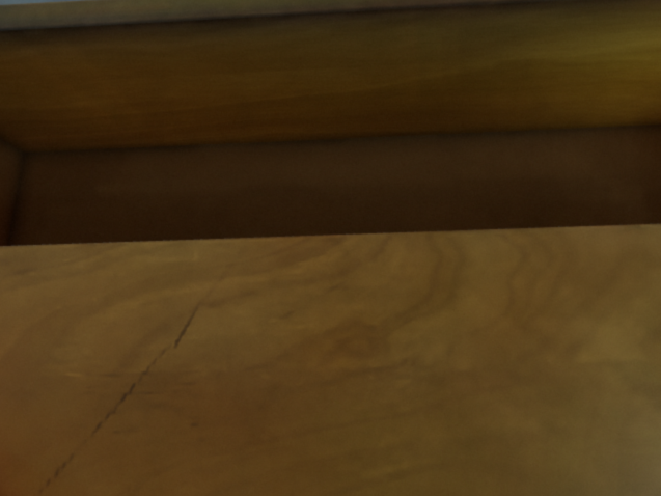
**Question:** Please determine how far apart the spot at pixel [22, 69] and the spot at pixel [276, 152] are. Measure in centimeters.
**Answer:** 20.9

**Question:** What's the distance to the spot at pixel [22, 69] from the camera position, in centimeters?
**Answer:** 43.3

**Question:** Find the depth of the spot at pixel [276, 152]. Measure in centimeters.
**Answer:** 52.1

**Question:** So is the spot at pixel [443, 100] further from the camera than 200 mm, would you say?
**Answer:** Yes.

